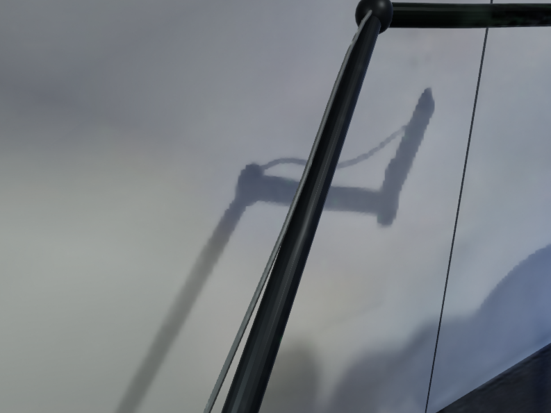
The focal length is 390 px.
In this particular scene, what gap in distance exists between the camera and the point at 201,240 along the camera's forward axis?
72.6 cm

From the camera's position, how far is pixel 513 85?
90.2 cm

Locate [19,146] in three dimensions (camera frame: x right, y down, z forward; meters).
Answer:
(-0.348, -0.082, 0.553)

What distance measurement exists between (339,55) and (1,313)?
2.290ft

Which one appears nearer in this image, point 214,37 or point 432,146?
point 214,37

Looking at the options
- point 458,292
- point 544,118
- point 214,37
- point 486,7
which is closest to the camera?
point 486,7

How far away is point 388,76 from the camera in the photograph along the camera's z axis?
74.7 centimetres

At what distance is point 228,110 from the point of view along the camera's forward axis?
0.648m

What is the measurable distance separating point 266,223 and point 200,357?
0.329 metres

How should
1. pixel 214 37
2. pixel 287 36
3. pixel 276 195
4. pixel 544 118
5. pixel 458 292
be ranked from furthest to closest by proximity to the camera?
pixel 458 292 > pixel 544 118 > pixel 276 195 > pixel 287 36 > pixel 214 37

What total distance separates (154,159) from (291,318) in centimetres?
49.1

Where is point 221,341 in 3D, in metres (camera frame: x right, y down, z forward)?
(-0.115, 0.289, 0.844)

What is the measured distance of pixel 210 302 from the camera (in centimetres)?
79.1

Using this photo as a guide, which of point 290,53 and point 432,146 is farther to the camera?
point 432,146

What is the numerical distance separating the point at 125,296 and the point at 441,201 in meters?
0.757

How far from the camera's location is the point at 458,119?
34.31 inches

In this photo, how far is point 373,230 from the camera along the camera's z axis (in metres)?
0.902

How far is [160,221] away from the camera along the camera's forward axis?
0.679 metres

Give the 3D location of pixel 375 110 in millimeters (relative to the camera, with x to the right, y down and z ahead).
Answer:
(204, -195, 767)

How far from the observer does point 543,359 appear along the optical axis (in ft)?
5.197

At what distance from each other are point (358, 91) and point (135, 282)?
0.530 m

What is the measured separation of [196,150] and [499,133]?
2.541 ft

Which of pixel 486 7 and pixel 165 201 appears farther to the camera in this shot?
pixel 165 201
